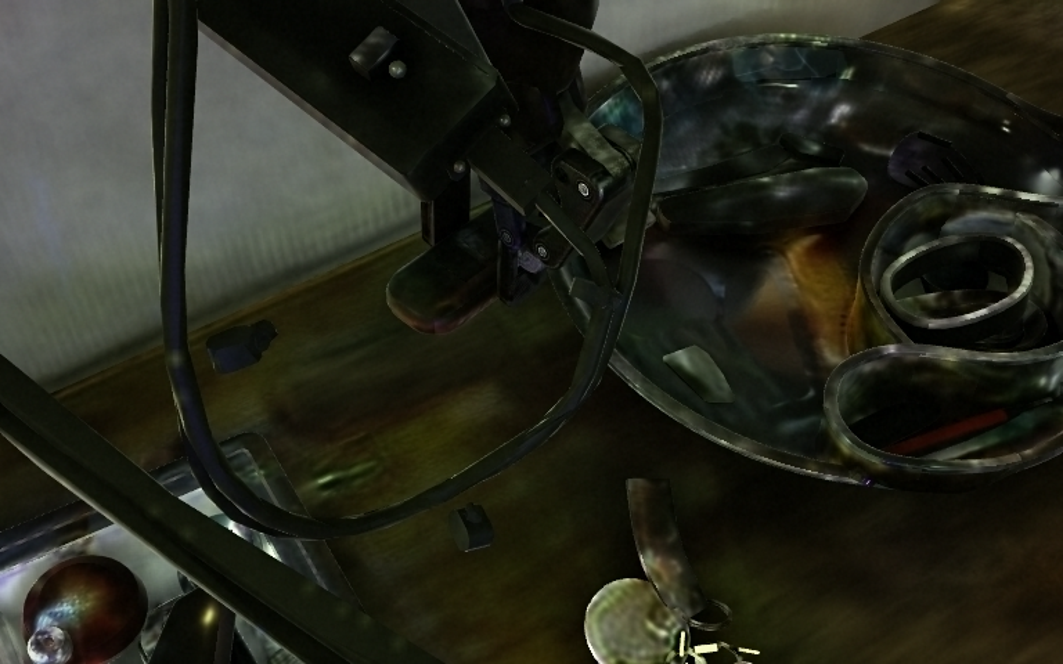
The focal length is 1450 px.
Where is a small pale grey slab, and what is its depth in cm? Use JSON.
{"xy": [703, 378], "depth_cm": 62.8}
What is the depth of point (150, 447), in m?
0.621
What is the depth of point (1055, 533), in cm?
59.5
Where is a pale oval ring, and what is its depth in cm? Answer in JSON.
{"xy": [934, 332], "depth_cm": 62.4}
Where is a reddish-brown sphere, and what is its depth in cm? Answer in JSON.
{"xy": [76, 624], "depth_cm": 52.6}
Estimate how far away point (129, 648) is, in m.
0.538
